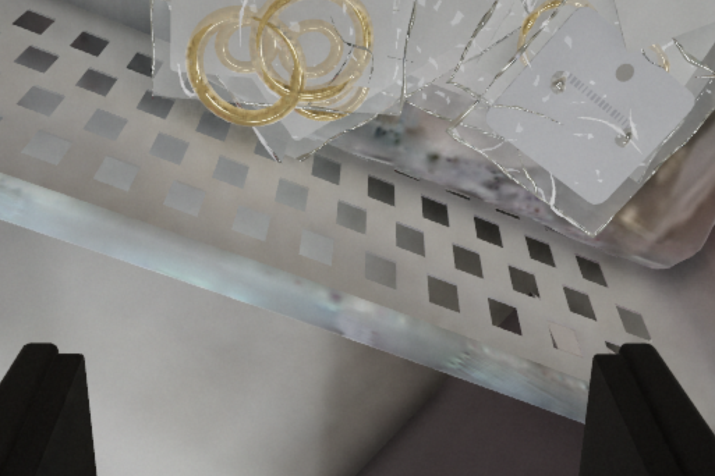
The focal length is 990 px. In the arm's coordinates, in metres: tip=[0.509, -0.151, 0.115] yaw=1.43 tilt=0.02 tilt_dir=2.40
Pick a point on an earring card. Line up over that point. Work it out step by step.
Earring card: pixel (502, 27)
Where the gripper would land: (324, 120)
Offset right in the image ≈ 0.039 m
Offset up in the image ≈ 0.023 m
Image right, in the arm's axes = (cos(yaw), sin(yaw)) = (cos(1.43), sin(1.43)) = (0.140, 0.990)
Image up, in the arm's axes = (-sin(yaw), cos(yaw)) = (-0.990, 0.140)
Move = offset right * image right + offset up * image up = 0.039 * (0.140, 0.990) + 0.023 * (-0.990, 0.140) = (-0.017, 0.042) m
New position = tip + move = (0.509, -0.151) + (-0.017, 0.042) = (0.492, -0.109) m
Distance to move = sqrt((-0.017)^2 + 0.042^2) = 0.045 m
Already lined up (within 0.02 m)? 0.045 >= 0.02, so no
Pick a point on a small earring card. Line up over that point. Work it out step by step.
Small earring card: pixel (583, 105)
Where the gripper would land: (324, 120)
Offset right in the image ≈ 0.058 m
Offset up in the image ≈ 0.005 m
Image right, in the arm's axes = (cos(yaw), sin(yaw)) = (cos(1.43), sin(1.43)) = (0.140, 0.990)
Image up, in the arm's axes = (-sin(yaw), cos(yaw)) = (-0.990, 0.140)
Move = offset right * image right + offset up * image up = 0.058 * (0.140, 0.990) + 0.005 * (-0.990, 0.140) = (0.003, 0.058) m
New position = tip + move = (0.509, -0.151) + (0.003, 0.058) = (0.512, -0.093) m
Distance to move = sqrt(0.003^2 + 0.058^2) = 0.058 m
Already lined up (within 0.02 m)? 0.058 >= 0.02, so no
